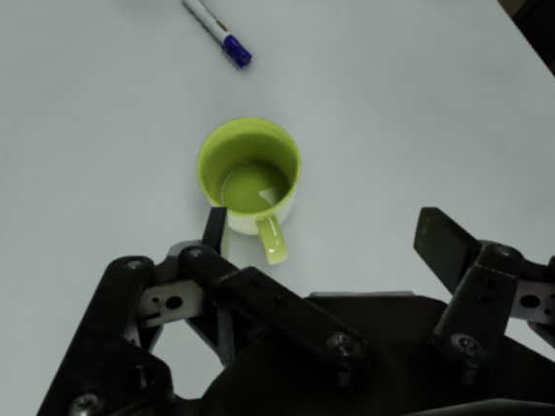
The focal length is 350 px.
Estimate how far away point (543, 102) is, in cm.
38.8
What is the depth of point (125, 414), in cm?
6.3
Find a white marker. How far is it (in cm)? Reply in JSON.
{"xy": [197, 4], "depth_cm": 41.9}
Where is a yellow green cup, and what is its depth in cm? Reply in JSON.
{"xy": [231, 166], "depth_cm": 37.4}
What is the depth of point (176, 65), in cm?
41.7
